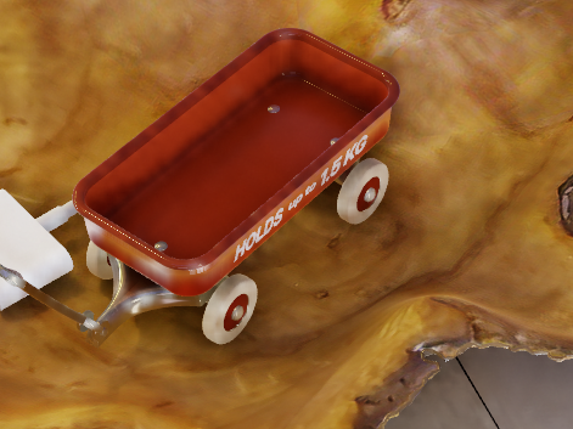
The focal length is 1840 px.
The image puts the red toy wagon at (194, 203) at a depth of 53.8 centimeters.
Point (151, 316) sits 54.2 centimeters from the camera.
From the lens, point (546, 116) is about 57.9 centimeters away.
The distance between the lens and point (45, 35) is 59.4 centimeters.
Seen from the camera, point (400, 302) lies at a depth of 52.3 centimeters.
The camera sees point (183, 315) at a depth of 54.3 centimeters.
